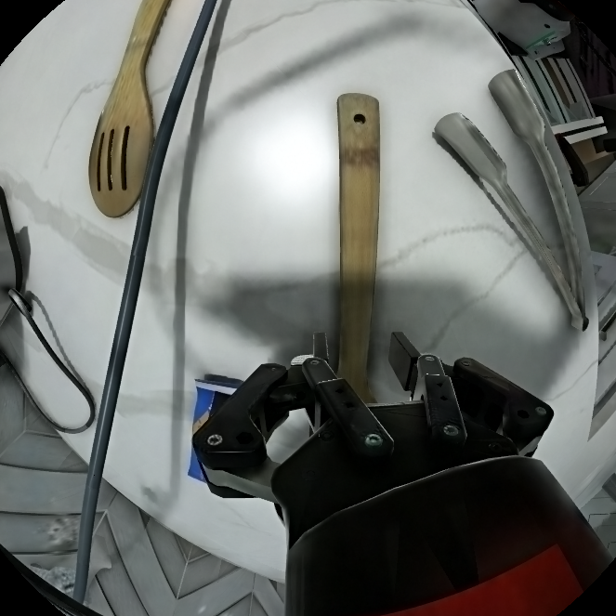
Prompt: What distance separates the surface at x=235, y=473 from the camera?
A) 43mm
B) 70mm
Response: B) 70mm

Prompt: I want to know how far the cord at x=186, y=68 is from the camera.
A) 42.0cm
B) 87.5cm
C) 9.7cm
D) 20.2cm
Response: C) 9.7cm

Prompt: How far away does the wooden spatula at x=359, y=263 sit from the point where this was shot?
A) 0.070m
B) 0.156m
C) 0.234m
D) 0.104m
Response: B) 0.156m

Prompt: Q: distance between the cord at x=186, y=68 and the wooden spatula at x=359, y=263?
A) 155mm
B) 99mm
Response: A) 155mm

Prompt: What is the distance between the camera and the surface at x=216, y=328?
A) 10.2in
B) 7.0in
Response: B) 7.0in

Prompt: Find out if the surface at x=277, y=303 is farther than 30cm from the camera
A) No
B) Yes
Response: A) No

